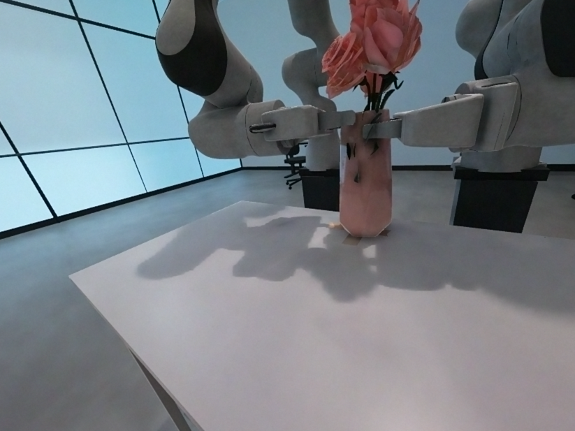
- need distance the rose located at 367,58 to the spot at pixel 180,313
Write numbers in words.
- three hundred sixty-eight millimetres
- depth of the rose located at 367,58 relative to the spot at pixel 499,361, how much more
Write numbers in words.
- seventy-seven millimetres
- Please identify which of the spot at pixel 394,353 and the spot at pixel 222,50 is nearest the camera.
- the spot at pixel 394,353
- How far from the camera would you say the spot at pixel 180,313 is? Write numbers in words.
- two hundred fifty-six millimetres
